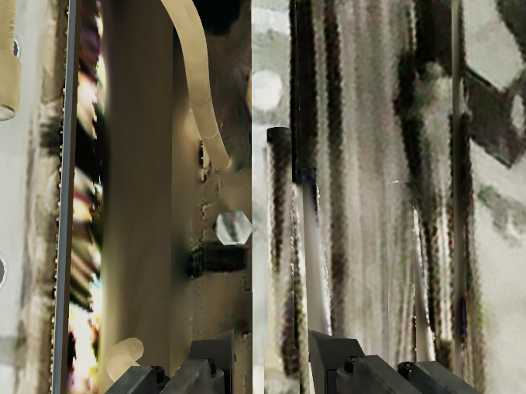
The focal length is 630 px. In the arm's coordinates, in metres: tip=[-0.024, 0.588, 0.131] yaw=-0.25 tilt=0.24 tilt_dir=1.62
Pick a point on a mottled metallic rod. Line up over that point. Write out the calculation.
Mottled metallic rod: pixel (286, 376)
Going straight down, the gripper lands at: (274, 327)
Error right in the image ≈ 0.004 m
Error up in the image ≈ -0.021 m
Image right, in the arm's axes = (cos(yaw), sin(yaw)) = (cos(-0.25), sin(-0.25)) = (0.969, -0.247)
Image up, in the arm's axes = (-sin(yaw), cos(yaw)) = (0.247, 0.969)
Move = error right × image right + error up × image up = 0.004 × (0.969, -0.247) + (-0.021) × (0.247, 0.969) = (-0.001, -0.021) m
Target = tip + move = (-0.024, 0.588) + (-0.001, -0.021) = (-0.025, 0.567) m
Distance to move = √((-0.001)² + (-0.021)²) = 0.021 m
Lined up before moving (within 0.02 m)? 0.021 ≥ 0.02, so no
